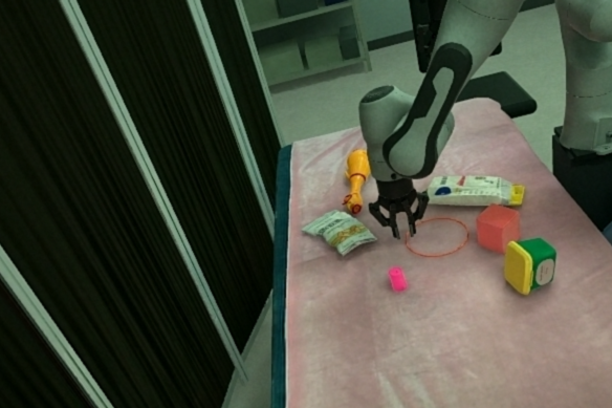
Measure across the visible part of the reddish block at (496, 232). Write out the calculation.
True size ≈ 9.5 cm
Opposite edges: (491, 249), (505, 206)
Apparent size = √((505 - 491)² + (249 - 206)²) = 45 px
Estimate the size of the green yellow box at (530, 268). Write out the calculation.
True size ≈ 9.9 cm
Opposite edges: (530, 239), (530, 291)
Apparent size = 291 - 239 = 52 px
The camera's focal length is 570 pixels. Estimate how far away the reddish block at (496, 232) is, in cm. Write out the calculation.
Depth = focal length × true size / apparent size = 570 × 9.5 / 45 = 120.3 cm
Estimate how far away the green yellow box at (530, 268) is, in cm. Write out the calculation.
Depth = focal length × true size / apparent size = 570 × 9.9 / 52 = 108.5 cm
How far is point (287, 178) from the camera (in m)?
1.701
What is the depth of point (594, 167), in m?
1.444
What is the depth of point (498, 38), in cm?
89.1
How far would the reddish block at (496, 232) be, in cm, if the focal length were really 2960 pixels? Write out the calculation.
Depth = focal length × true size / apparent size = 2960 × 9.5 / 45 = 624.9 cm
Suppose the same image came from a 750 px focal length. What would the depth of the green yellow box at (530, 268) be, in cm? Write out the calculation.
Depth = focal length × true size / apparent size = 750 × 9.9 / 52 = 142.8 cm
